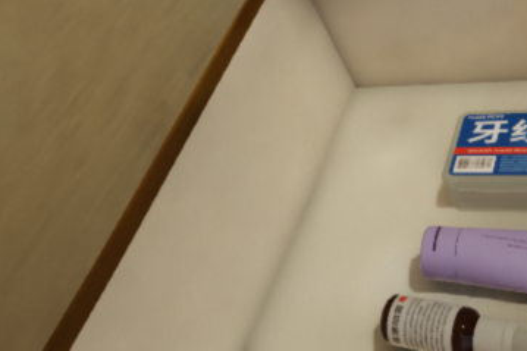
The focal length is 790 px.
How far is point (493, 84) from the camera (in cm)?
52.1
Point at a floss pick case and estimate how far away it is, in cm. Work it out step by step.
Pixel: (476, 178)
Edges: (526, 110), (526, 212)
Size in pixels = 212 − 110 = 102 px
Physical size ≈ 5.9 cm
Depth = focal length × physical size / size in pixels = 790 × 5.9 / 102 = 45.7 cm
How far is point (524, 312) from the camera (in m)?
0.395
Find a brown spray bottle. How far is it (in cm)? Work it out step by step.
Pixel: (436, 320)
Edges: (380, 317), (501, 338)
Size in pixels = √((501 − 380)² + (338 − 317)²) = 123 px
Physical size ≈ 6.1 cm
Depth = focal length × physical size / size in pixels = 790 × 6.1 / 123 = 39.2 cm
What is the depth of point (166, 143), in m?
0.373
